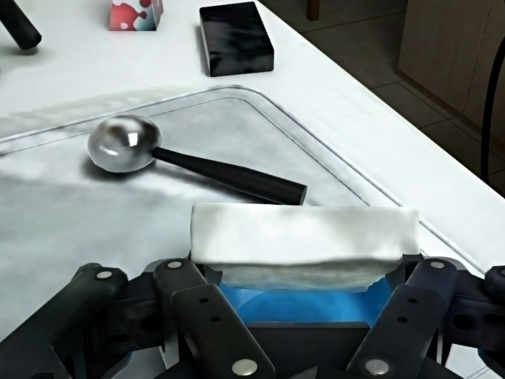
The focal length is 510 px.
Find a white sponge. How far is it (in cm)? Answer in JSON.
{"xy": [241, 246], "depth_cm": 15.7}
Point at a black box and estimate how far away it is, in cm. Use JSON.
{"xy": [229, 38], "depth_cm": 53.9}
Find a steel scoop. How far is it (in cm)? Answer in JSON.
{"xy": [123, 139], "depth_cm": 37.1}
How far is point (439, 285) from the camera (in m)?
0.136
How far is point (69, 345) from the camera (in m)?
0.119
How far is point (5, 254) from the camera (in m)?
0.327
